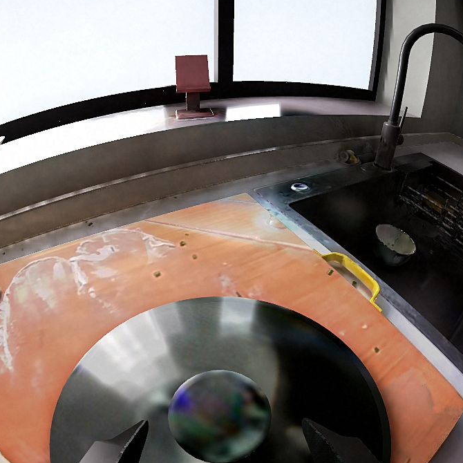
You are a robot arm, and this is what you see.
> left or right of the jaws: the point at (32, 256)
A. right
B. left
B
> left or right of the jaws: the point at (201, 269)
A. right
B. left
B
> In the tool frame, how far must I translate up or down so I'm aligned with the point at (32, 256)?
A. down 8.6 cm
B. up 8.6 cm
B
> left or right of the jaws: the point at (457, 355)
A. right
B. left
A
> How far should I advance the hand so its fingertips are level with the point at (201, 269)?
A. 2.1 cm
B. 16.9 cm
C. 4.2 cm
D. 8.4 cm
B
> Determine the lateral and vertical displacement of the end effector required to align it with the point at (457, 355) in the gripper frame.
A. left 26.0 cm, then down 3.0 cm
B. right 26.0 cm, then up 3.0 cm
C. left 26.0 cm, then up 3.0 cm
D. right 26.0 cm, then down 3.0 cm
D
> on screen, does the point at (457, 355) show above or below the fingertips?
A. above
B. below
A
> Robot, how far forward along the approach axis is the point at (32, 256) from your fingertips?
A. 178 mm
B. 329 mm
A
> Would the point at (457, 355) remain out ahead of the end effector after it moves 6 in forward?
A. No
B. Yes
A
